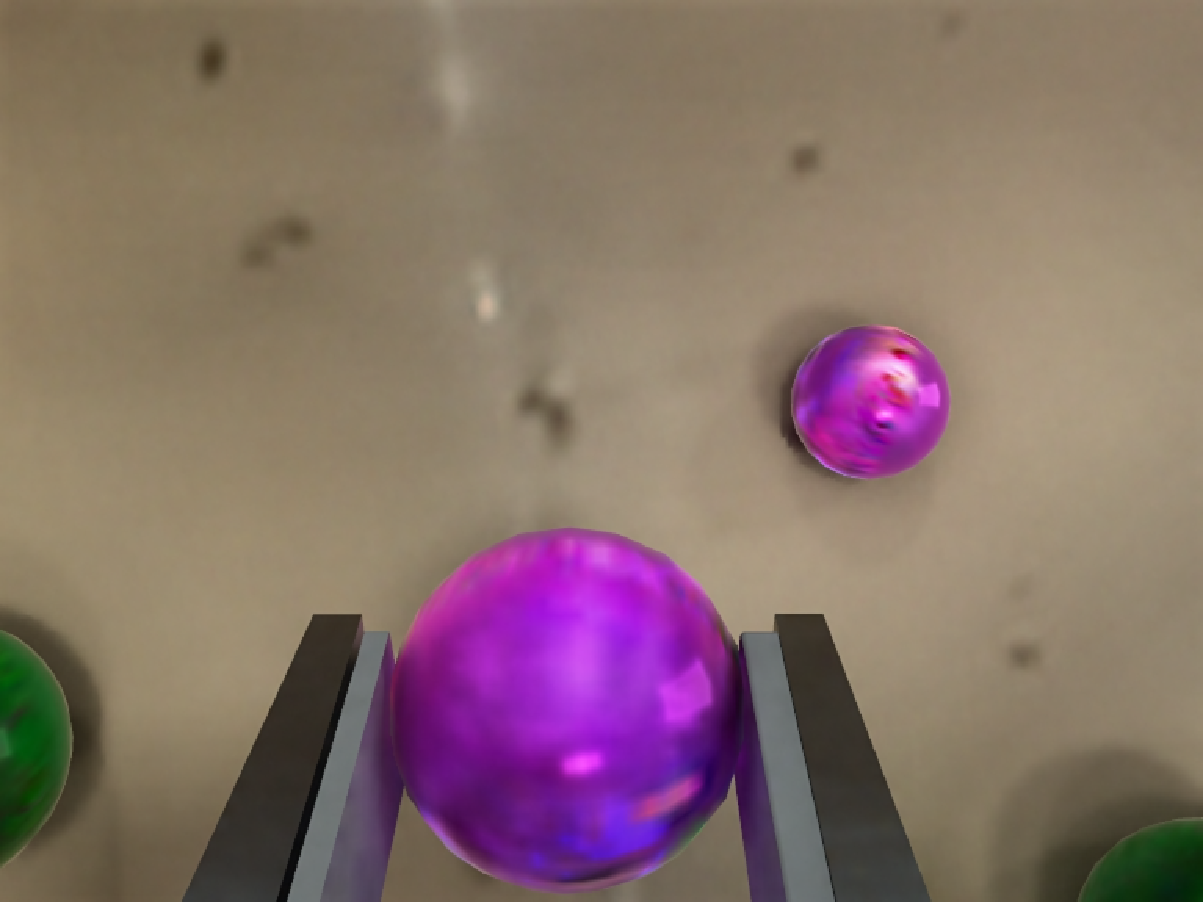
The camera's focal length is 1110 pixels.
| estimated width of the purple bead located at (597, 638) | 0.028 m. |
